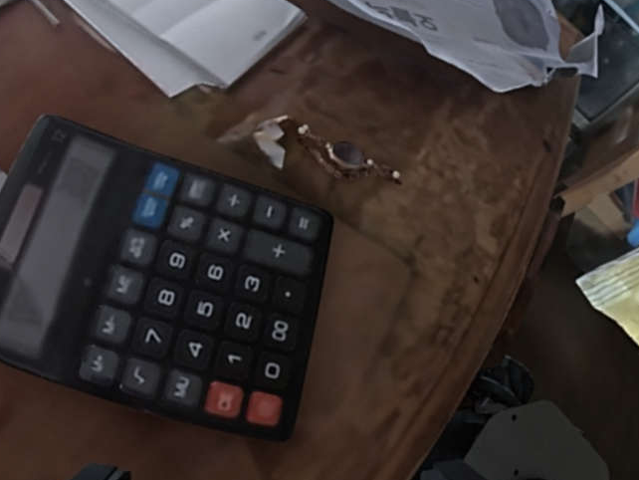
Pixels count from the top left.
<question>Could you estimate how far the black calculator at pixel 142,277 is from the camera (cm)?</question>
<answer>17.9</answer>
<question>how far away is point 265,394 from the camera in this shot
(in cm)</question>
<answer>18.4</answer>
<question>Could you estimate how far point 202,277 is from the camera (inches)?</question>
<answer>7.5</answer>
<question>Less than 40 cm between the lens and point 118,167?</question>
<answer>Yes</answer>
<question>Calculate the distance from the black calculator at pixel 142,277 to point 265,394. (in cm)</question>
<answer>7.8</answer>
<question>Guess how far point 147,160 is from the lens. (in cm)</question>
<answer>19.9</answer>
